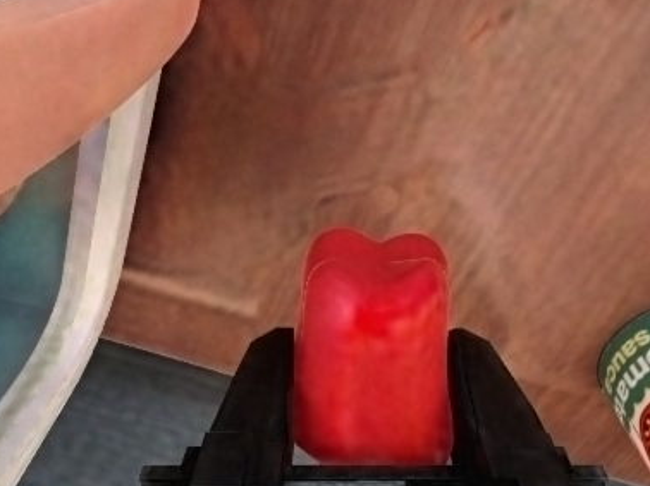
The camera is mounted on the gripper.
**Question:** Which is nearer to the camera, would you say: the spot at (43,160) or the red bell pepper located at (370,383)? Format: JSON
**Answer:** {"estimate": "spot at (43,160)"}

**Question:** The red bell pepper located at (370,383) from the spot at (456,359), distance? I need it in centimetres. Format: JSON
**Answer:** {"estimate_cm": 2.5}

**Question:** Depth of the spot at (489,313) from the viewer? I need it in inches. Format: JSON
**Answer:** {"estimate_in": 8.3}

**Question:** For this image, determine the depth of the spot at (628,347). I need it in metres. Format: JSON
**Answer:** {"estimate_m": 0.203}

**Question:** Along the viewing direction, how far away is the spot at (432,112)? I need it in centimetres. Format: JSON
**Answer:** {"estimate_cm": 16.8}

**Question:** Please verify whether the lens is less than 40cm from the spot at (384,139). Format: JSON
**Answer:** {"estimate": true}

